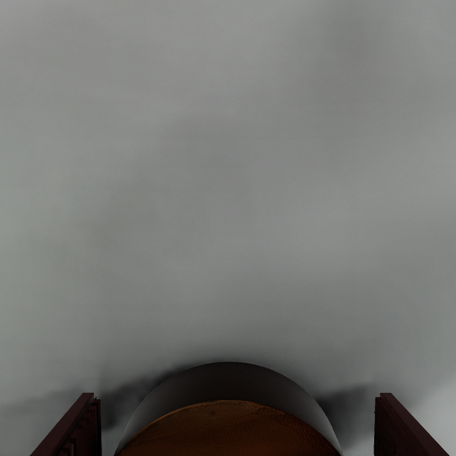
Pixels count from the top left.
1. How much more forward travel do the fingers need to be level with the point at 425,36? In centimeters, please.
0.8
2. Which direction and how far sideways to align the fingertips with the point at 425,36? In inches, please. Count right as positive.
+2.5
